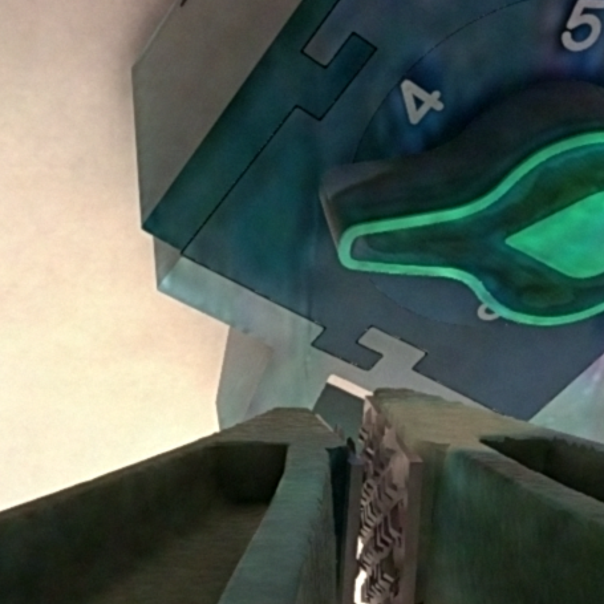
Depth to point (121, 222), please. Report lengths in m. 0.270
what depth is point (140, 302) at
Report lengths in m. 0.288
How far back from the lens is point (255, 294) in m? 0.193
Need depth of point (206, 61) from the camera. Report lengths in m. 0.187
